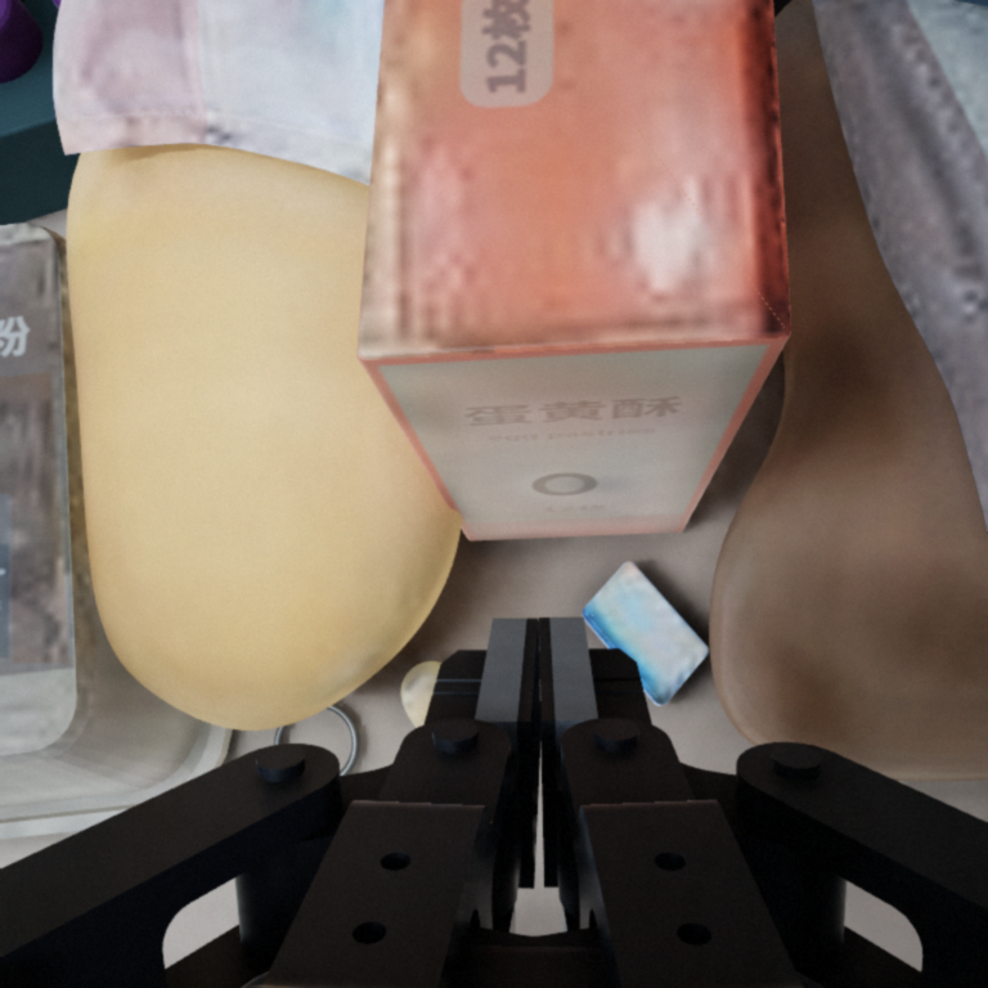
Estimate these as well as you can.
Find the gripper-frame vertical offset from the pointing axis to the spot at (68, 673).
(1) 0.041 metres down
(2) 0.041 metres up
(1)
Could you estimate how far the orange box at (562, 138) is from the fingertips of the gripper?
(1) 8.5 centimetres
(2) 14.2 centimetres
(1)
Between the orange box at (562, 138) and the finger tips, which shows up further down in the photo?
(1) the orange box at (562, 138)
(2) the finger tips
(2)
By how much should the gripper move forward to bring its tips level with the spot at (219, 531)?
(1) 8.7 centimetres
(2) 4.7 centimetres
(1)
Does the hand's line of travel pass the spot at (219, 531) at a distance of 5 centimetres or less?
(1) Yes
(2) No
(2)
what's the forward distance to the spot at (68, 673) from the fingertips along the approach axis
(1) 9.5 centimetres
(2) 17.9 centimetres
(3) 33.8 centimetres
(1)
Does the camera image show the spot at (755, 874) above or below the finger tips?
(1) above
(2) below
(2)
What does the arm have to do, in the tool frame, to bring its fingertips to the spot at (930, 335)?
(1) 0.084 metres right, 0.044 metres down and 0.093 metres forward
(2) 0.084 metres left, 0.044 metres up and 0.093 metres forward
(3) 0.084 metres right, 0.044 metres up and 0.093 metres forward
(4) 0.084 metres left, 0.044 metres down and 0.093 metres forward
(3)
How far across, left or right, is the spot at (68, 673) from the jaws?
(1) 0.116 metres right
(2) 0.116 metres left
(2)
